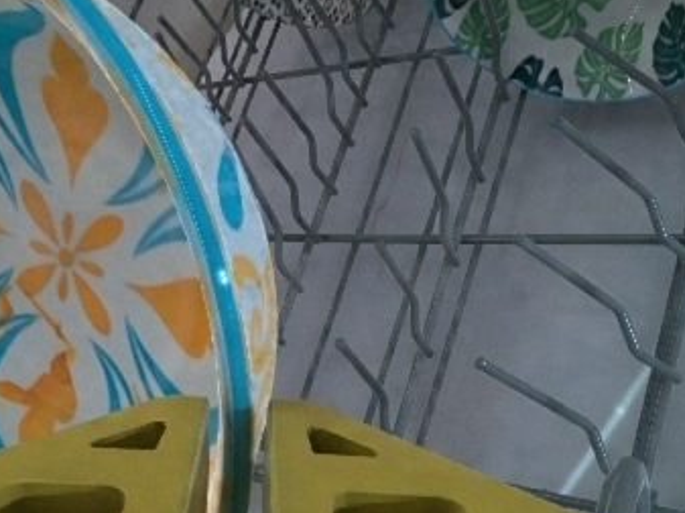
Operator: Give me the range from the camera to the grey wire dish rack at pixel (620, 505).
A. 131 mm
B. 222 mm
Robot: A. 131 mm
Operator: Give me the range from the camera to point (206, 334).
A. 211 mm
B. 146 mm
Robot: B. 146 mm
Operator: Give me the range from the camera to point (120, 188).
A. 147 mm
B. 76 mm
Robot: A. 147 mm
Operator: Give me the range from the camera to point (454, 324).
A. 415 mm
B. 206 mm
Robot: A. 415 mm
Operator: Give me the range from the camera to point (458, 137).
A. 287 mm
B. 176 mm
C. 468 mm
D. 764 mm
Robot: C. 468 mm
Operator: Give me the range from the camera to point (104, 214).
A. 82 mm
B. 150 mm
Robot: B. 150 mm
